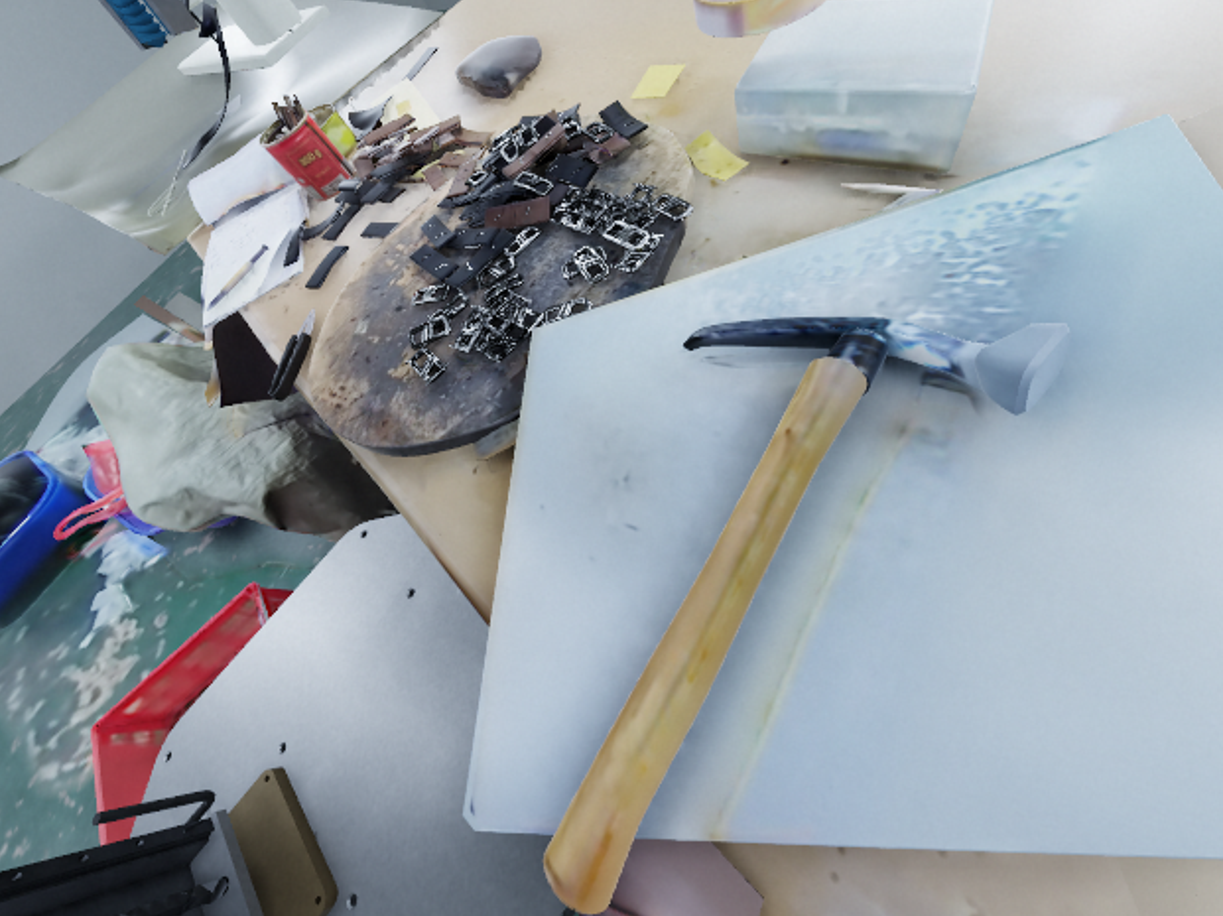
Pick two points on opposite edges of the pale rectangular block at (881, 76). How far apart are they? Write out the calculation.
Actual span ~ 14.8 cm
Endpoints: (750, 62), (976, 86)
Apparent span = sqrt((976 - 750)**2 + (86 - 62)**2) = 227 px
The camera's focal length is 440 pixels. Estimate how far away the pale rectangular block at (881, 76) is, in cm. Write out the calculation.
Depth = focal length * actual span / apparent span = 440 * 14.8 / 227 = 28.7 cm
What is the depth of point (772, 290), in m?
0.233
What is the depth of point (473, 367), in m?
0.314
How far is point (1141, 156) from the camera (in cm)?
18.3
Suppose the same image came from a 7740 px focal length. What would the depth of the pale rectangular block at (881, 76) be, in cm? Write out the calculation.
Depth = focal length * actual span / apparent span = 7740 * 14.8 / 227 = 504.6 cm
